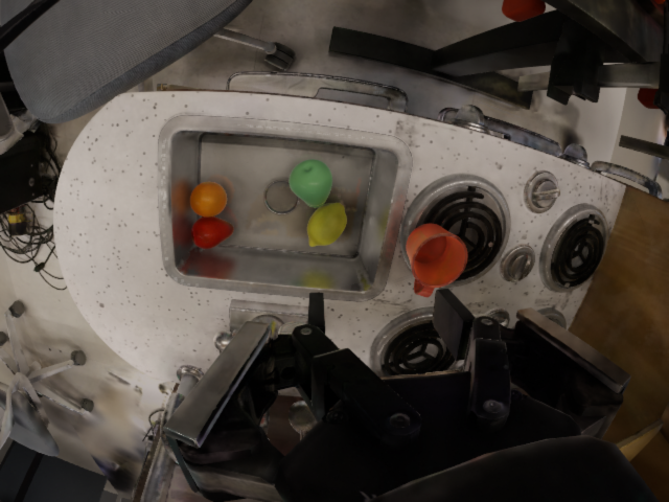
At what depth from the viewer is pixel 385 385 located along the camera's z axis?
81mm

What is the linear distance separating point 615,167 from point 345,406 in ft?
1.935

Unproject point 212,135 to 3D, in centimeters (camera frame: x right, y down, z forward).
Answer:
(-14.0, -13.3, 34.2)

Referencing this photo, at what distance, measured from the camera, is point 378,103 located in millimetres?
793

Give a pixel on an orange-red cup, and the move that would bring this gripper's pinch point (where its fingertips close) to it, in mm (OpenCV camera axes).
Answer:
(443,253), offset (91, -23, 159)

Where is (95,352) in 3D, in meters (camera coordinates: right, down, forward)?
(-1.007, 0.430, 1.073)

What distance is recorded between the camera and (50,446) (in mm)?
786

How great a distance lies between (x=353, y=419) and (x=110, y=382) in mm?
1577

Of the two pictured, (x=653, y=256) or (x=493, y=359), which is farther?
(x=653, y=256)

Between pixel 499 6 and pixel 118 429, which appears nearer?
pixel 499 6

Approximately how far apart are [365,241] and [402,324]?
0.111 m

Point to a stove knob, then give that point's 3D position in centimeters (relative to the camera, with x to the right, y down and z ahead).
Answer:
(523, 266), at (23.2, 1.9, 35.5)

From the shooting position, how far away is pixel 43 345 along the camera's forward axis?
41.18 inches

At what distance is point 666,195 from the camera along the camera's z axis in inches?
38.78

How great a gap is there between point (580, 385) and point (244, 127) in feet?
0.999

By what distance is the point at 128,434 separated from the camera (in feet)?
4.356

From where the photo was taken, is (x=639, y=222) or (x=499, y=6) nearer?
(x=639, y=222)

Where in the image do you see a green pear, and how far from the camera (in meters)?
[306, 176], 0.331 meters

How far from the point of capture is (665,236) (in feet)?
0.882

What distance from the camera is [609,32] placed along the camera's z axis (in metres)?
0.109
